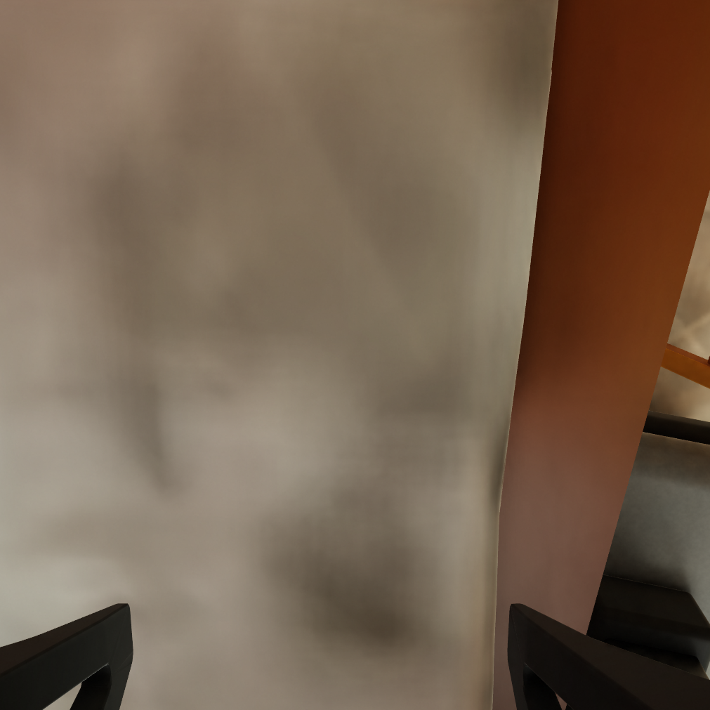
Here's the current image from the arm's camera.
I want the one farther from the camera, the spot at pixel <109, 628> or the spot at pixel <387, 667>.
spot at pixel <387, 667>
Identify whichever of the spot at pixel <513, 516> and the spot at pixel <294, 64> lies farther from the camera.
spot at pixel <513, 516>
i need the depth for the spot at pixel <326, 391>
Answer in meters. No need to be exact. Leave out the unit.
0.19
Report the point-to-point distance between the spot at pixel <294, 64> and the spot at pixel <513, 516>. Answer in meters. No need to be exact. Leave out the unit.
0.15
distance camera the spot at pixel <642, 645>
Answer in meters. No need to be exact. Leave out the unit.
0.77
The spot at pixel <222, 287> — depth, in meters? No need to be exact. Leave out the unit.
0.19
